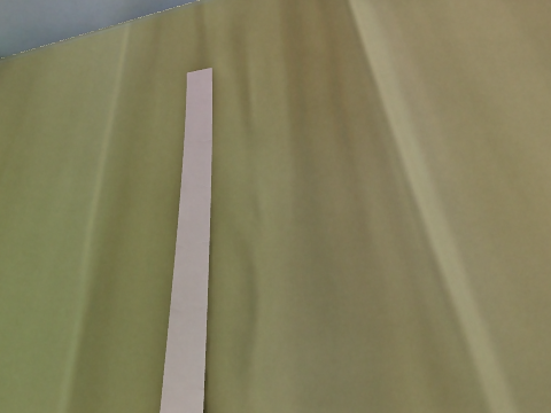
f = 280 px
Let me know the depth of the point at (293, 356). Use a full sentence.

Looking through the camera, the point at (293, 356) is about 96mm away.

Camera distance of the point at (25, 209)? Use a full sentence.

Seen from the camera, the point at (25, 209) lies at a depth of 142mm.

How far does the point at (156, 289) lie from the point of view of this shot? Use a full sentence.

The distance between the lens and the point at (156, 289) is 113mm.

How much distance lies between the point at (156, 289) and the point at (489, 43), point to point? Use a full sentence.

The actual distance between the point at (156, 289) and the point at (489, 43) is close to 181mm.

